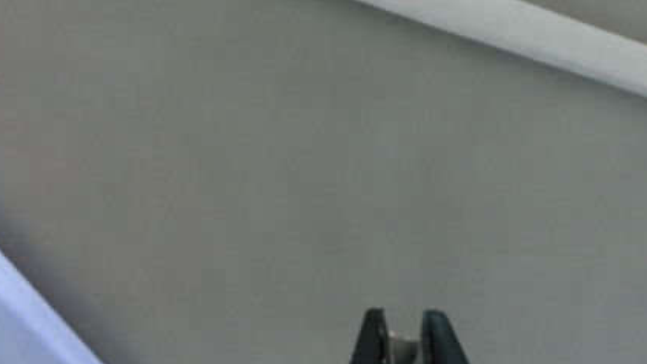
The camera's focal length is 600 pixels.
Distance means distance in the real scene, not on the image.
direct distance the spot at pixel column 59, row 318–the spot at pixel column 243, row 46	107 millimeters
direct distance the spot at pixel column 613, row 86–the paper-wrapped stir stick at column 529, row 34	22 millimeters
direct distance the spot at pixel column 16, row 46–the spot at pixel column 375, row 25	68 millimeters
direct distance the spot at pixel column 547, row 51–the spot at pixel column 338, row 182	52 millimeters
